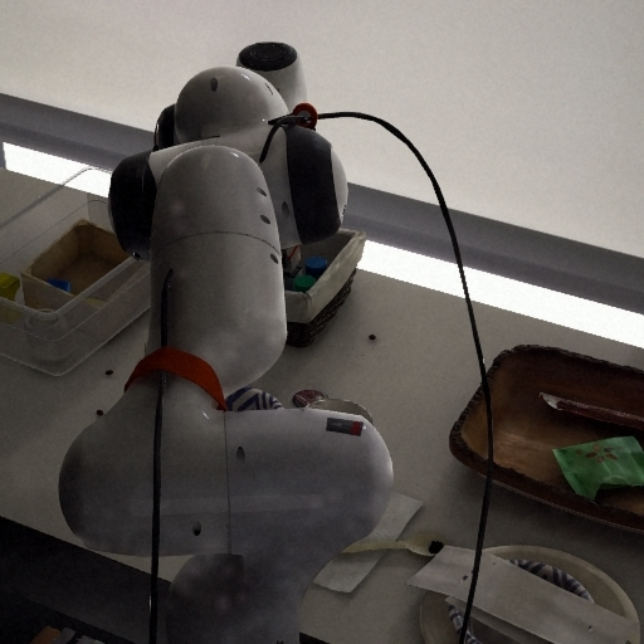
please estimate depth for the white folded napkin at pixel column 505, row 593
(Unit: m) 1.59 metres.
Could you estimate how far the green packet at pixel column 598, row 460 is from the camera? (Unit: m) 1.77 metres.
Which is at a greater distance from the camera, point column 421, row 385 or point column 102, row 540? Point column 421, row 385.
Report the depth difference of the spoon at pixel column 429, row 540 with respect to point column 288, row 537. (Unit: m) 0.55 metres.
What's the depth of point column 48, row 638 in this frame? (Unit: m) 1.60 metres.
